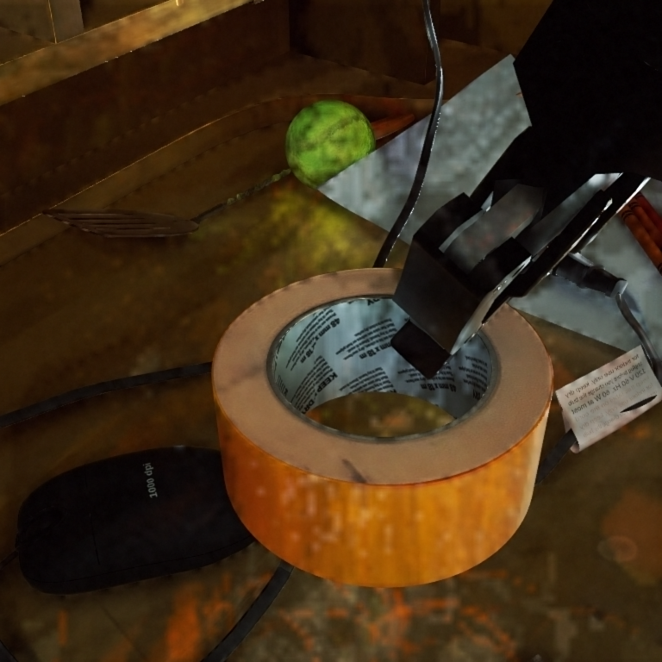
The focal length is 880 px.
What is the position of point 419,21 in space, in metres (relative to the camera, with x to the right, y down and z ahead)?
(0.070, -0.244, 0.697)

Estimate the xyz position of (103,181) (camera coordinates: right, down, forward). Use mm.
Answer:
(-153, -101, 597)

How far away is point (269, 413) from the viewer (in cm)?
28.2

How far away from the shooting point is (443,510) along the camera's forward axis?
26.7 centimetres

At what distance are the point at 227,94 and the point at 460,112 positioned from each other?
0.191m

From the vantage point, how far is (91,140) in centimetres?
62.9

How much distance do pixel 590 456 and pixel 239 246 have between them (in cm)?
26.0

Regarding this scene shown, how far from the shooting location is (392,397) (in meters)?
0.453

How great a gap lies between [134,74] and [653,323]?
0.398 meters

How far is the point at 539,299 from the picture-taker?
520mm

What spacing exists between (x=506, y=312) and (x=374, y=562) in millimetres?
106

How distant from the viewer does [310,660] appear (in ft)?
1.096

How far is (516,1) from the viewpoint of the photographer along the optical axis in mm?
756

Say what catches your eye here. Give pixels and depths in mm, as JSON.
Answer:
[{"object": "black computer mouse", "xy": [142, 502], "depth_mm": 357}, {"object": "tennis ball", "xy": [346, 142], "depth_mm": 582}, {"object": "spatula", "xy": [84, 221], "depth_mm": 534}, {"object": "tape roll", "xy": [390, 497], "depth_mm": 259}]

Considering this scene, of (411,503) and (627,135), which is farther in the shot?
(411,503)

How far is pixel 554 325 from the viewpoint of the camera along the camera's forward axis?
0.502 m

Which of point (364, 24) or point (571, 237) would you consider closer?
point (571, 237)

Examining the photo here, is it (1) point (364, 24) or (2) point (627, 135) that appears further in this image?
(1) point (364, 24)
